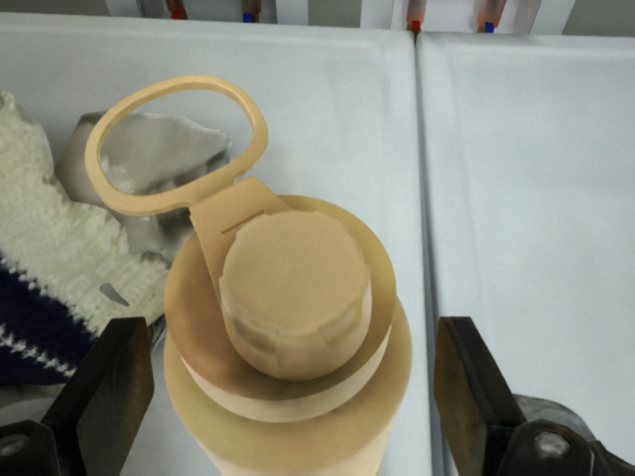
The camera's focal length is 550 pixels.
estimated depth of point (61, 188) (millimeters): 371
point (71, 372) z distance from camera (millimeters): 338
depth to point (534, 433) (millimeters): 85
point (67, 397) camera distance (millimeters): 98
point (67, 397) / point (273, 240) distance (millimeters): 63
depth reading for point (176, 10) (millimeters): 801
point (273, 240) depth (from camera) (millimeters): 144
3D distance between point (534, 433) and point (71, 372) (millimeters): 317
